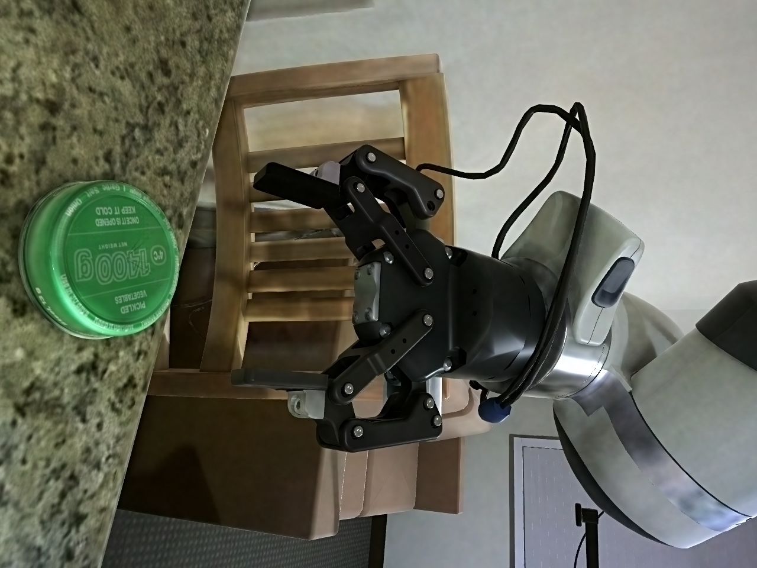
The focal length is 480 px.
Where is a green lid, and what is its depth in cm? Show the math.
Position in the image: (89, 286)
Edge pixels: (18, 259), (179, 259)
Span in the image = 179 − 18 = 161 px
Real span ≈ 7.0 cm
Depth = focal length × real span / span in the image = 480 × 7.0 / 161 = 20.9 cm
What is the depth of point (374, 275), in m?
0.242
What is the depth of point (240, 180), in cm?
73.8
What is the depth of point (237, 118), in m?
0.728
